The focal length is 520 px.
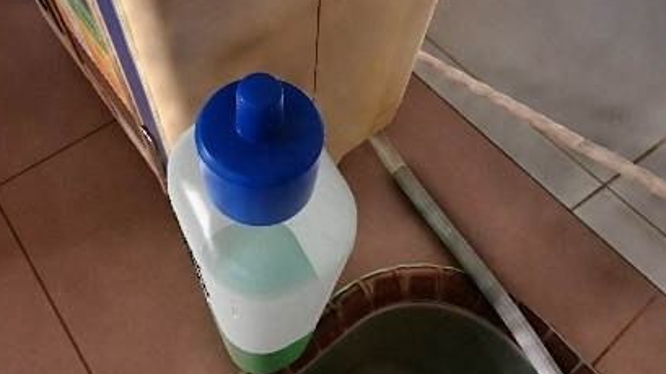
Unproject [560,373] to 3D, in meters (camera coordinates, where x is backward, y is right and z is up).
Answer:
(-0.297, 0.115, -0.095)

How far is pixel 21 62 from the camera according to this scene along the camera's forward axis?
0.347 meters

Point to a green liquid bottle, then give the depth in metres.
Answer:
(310, 252), 0.129 metres

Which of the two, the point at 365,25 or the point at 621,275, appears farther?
the point at 621,275

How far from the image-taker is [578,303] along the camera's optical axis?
1.067ft

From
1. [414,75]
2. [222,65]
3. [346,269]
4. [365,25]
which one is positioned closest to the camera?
[222,65]

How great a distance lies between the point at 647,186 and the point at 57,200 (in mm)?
317

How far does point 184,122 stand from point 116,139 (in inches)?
7.49

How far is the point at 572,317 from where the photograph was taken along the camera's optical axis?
321 millimetres

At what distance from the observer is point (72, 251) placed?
29.6cm

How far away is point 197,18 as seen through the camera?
128 millimetres

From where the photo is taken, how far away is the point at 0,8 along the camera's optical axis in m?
0.366

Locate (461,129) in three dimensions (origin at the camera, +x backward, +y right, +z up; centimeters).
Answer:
(-36.8, 8.6, 4.2)

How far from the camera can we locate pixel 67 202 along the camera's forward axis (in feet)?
1.010

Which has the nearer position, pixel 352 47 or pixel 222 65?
pixel 222 65

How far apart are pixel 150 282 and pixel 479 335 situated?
205 mm

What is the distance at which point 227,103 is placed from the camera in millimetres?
111

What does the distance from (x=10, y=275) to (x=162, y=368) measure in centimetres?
10.6
